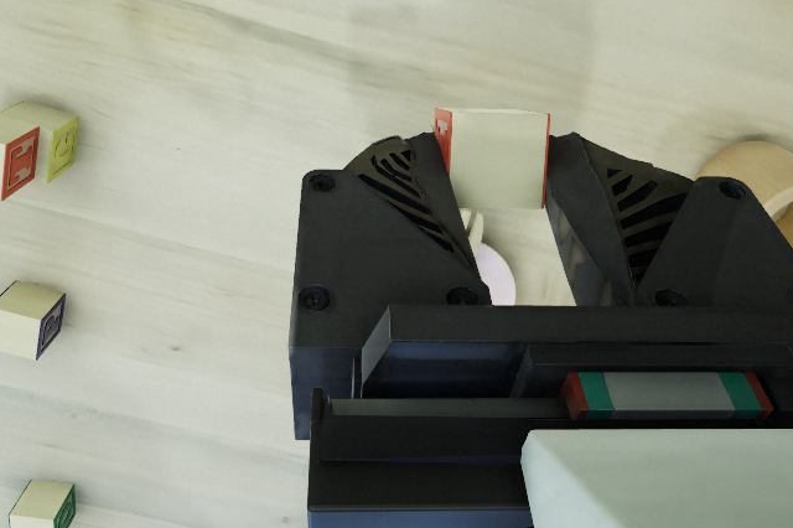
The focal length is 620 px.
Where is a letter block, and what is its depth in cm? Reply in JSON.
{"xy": [508, 146], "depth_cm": 18.5}
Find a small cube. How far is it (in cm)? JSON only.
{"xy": [36, 324], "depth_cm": 34.9}
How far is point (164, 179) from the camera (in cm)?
34.7
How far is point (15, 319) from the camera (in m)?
0.348
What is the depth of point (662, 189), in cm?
16.7
